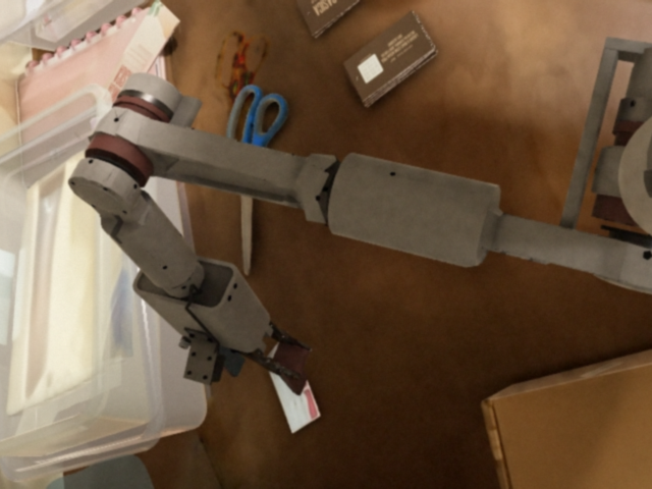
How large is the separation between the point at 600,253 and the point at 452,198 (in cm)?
8.9

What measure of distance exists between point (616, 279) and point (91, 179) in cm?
33.0

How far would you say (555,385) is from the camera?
0.688 metres

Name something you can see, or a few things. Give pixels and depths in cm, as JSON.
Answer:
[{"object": "blue scissors", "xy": [258, 136], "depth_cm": 94.6}]

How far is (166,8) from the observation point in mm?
1025

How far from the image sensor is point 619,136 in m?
0.497

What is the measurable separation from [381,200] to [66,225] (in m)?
0.498

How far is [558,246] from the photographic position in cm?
50.1

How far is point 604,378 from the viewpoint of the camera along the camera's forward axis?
0.670 metres

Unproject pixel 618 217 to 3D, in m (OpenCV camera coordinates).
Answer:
(0.160, -0.015, 0.483)

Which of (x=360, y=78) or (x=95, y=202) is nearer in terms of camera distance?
(x=95, y=202)

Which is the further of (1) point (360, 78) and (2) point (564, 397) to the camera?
(1) point (360, 78)

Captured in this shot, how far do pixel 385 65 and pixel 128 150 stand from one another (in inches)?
14.20

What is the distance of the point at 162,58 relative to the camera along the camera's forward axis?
1.029 m

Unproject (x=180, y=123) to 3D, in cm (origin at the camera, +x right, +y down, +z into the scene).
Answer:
(-10.0, -8.3, 60.8)

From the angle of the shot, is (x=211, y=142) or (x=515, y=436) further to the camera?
(x=515, y=436)

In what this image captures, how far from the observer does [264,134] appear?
942 mm

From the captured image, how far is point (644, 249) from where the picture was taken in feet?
1.562
